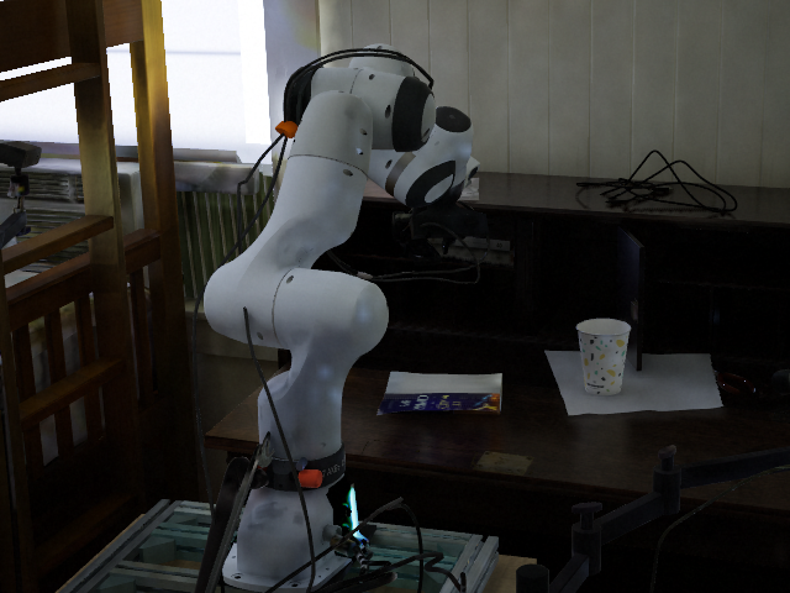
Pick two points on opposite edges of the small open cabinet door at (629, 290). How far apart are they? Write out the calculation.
Actual size ≈ 22.9 cm
Edges: (628, 360), (631, 233)
Apparent size = √((631 - 628)² + (360 - 233)²) = 127 px
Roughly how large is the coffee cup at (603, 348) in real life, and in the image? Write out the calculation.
Actual size ≈ 13.2 cm
Edges: (603, 318), (603, 395)
Apparent size = 395 - 318 = 77 px
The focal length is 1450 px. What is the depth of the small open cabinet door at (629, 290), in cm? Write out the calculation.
Depth = focal length × actual size / apparent size = 1450 × 22.9 / 127 = 261.5 cm
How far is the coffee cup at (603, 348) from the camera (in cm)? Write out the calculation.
Depth = focal length × actual size / apparent size = 1450 × 13.2 / 77 = 248.6 cm
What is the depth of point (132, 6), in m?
2.939
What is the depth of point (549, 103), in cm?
286.8
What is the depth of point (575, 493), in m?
2.128
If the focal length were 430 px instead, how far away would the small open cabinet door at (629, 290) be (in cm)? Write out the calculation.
Depth = focal length × actual size / apparent size = 430 × 22.9 / 127 = 77.5 cm
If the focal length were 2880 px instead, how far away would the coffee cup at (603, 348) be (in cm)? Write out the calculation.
Depth = focal length × actual size / apparent size = 2880 × 13.2 / 77 = 493.7 cm
